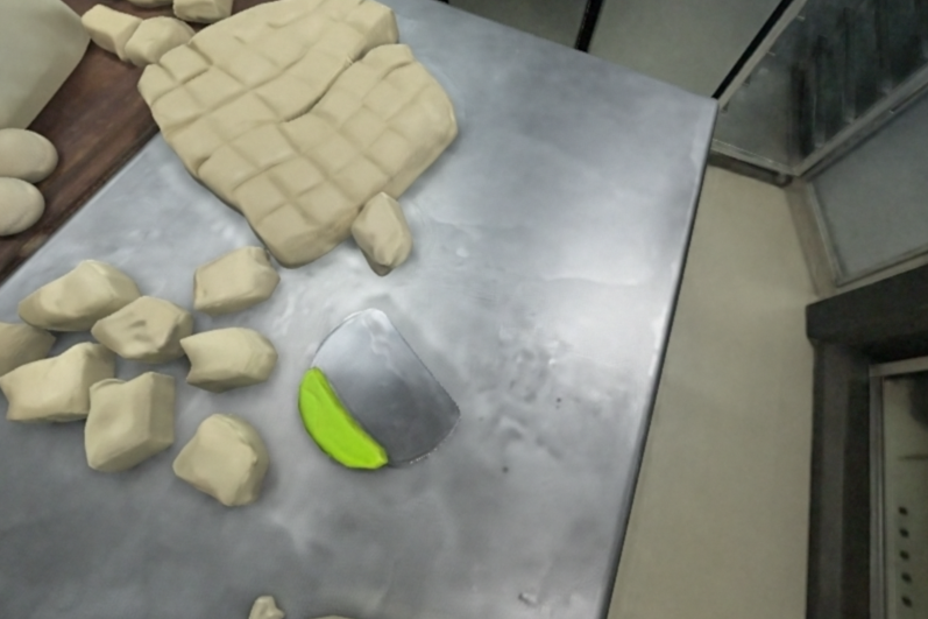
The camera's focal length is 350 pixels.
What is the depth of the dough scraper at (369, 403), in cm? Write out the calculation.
True size ≈ 15.1 cm
Edge pixels: (321, 342), (415, 460)
Size in the image = sqrt((415 - 321)^2 + (460 - 342)^2) = 151 px
Depth = focal length * true size / size in the image = 350 * 15.1 / 151 = 35.0 cm
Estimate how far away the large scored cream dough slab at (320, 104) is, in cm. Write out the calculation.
True size ≈ 30.4 cm
Edge pixels: (199, 184), (409, 46)
Size in the image = sqrt((409 - 199)^2 + (184 - 46)^2) = 251 px
Depth = focal length * true size / size in the image = 350 * 30.4 / 251 = 42.4 cm
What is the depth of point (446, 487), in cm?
32.3
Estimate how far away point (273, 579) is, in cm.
28.8
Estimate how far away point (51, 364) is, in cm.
30.2
